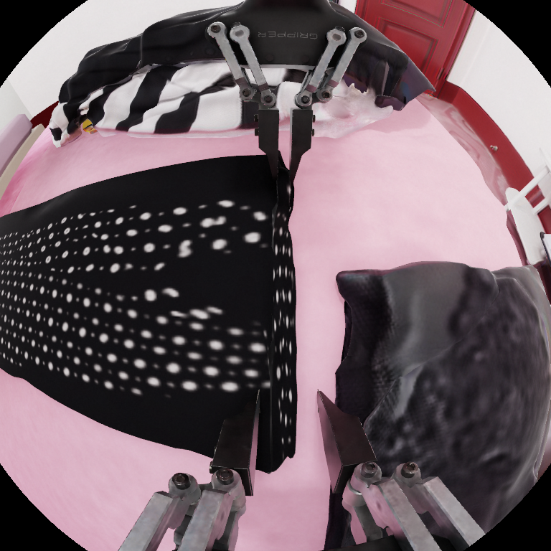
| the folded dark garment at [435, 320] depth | 0.102m |
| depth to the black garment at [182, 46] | 0.154m |
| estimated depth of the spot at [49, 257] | 0.145m |
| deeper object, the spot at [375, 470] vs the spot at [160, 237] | The spot at [160, 237] |
